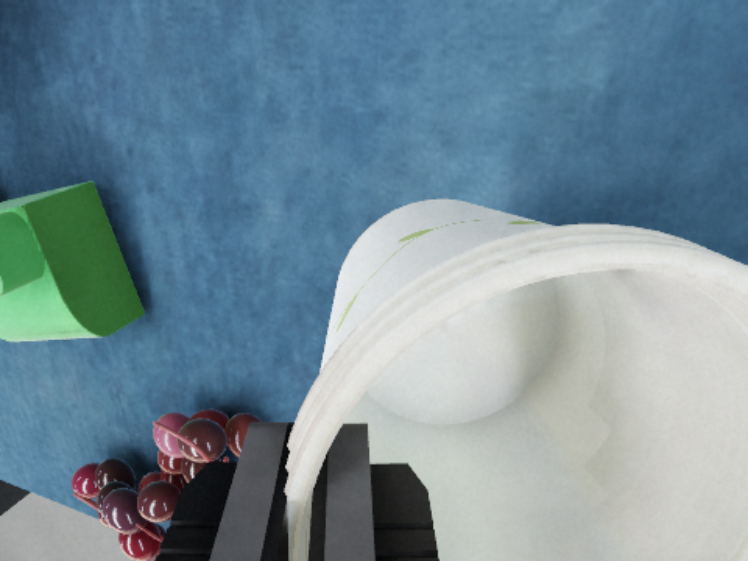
The left/right displacement of the green block at (x=47, y=253) relative to the tool tip is twelve centimetres left.
The remaining forward travel before the fingers are even with the green block at (x=47, y=253) is seventeen centimetres.
